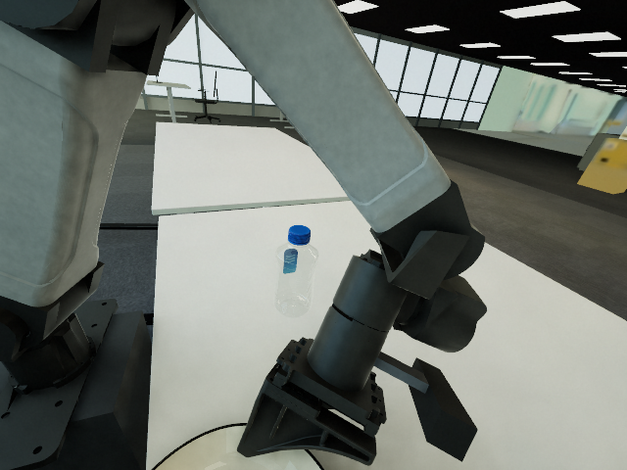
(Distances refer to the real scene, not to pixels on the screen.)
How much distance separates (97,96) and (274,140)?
1.586 metres

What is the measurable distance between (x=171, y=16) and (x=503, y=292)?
0.659 meters

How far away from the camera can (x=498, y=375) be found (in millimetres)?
371

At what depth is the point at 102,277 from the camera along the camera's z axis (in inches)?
58.80

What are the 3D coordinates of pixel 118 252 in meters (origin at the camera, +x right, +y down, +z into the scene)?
(-1.266, 0.111, 1.707)

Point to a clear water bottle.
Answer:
(297, 274)

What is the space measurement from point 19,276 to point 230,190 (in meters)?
0.681

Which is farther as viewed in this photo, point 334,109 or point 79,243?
point 79,243

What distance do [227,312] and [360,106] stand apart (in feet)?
1.211

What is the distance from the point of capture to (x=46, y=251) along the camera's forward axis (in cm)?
19.2

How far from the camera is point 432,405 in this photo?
198mm

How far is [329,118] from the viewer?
0.148 metres

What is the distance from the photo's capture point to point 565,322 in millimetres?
482

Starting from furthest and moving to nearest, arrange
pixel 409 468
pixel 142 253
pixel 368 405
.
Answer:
pixel 142 253 → pixel 409 468 → pixel 368 405

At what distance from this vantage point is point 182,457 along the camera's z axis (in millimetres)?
233

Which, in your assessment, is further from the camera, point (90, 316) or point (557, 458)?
point (90, 316)

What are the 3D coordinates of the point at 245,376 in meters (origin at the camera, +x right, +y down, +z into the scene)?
(-0.085, 0.177, 0.330)

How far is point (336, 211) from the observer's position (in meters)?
0.805
